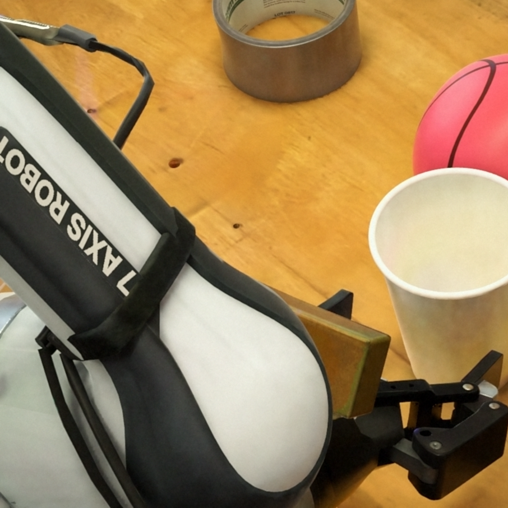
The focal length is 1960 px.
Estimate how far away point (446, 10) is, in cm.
128.0
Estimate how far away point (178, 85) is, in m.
1.263
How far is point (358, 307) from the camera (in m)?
1.121
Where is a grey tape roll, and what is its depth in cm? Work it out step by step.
Location: (335, 48)
Endpoints: (219, 36), (358, 18)
Size in pixels = √((358 - 219)² + (36 - 18)²) = 140 px
Real size ≈ 8.7 cm
Distance = focal length · real size / size in pixels = 1960 · 8.7 / 140 = 121.8 cm
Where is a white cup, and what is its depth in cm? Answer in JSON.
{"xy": [483, 253], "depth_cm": 106.8}
